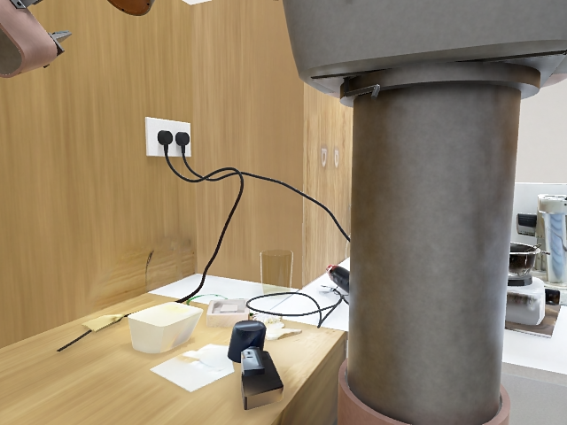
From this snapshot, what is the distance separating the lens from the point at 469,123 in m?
0.328

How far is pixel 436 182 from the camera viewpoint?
1.105 feet

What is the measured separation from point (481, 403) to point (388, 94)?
0.296 m

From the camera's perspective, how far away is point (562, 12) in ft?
0.883

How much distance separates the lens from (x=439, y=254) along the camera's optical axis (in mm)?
343

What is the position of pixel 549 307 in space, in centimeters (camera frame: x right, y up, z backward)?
(54.9, -19.6, -81.6)

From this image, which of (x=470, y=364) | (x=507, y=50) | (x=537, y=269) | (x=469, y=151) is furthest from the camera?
(x=537, y=269)

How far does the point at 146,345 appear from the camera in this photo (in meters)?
0.627

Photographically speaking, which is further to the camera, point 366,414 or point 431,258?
point 366,414

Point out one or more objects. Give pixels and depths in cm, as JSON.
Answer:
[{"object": "square container", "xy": [227, 314], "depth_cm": 72.9}, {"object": "white tapered block", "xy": [149, 338], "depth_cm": 62.1}, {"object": "pale yellow wax", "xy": [110, 319], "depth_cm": 73.5}, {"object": "clear tumbler", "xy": [278, 262], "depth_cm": 86.4}]

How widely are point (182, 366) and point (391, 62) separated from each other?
1.631 ft

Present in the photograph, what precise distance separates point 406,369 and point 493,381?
8.6cm

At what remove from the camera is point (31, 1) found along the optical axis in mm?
479

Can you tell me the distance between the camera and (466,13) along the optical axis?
0.289 m

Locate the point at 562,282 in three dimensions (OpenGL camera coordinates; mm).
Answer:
(643, -163, -914)

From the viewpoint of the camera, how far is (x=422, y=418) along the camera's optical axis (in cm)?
36.4

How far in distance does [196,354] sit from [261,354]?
4.43 inches

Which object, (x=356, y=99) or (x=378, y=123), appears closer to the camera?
(x=378, y=123)
